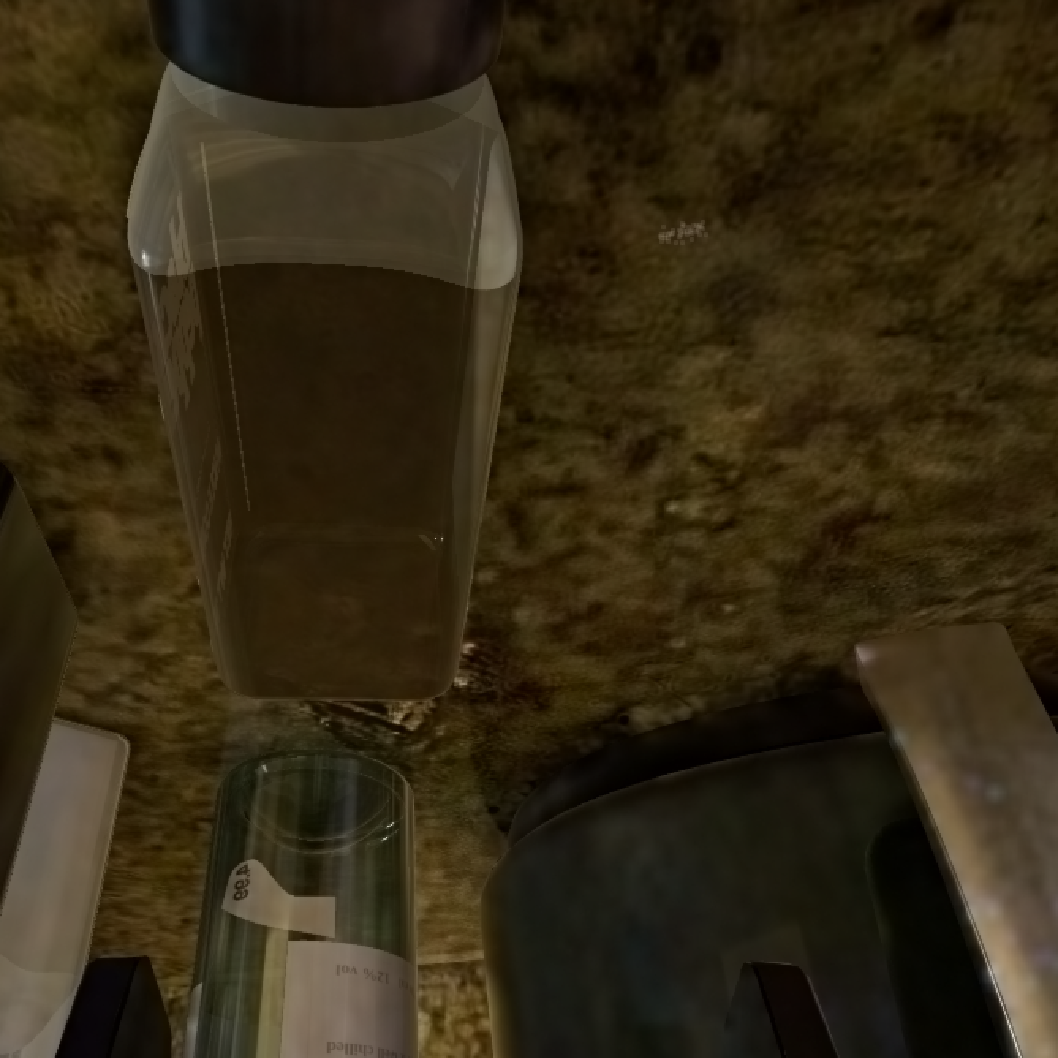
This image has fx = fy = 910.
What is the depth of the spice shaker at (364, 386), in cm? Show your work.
True size ≈ 5.2 cm
Endpoints: (156, 378), (502, 392)
Size in the image = √((502 - 156)² + (392 - 378)²) = 346 px
Depth = focal length × true size / size in the image = 910 × 5.2 / 346 = 13.7 cm
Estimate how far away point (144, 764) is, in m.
0.336
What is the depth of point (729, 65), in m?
0.153
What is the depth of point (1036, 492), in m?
0.235
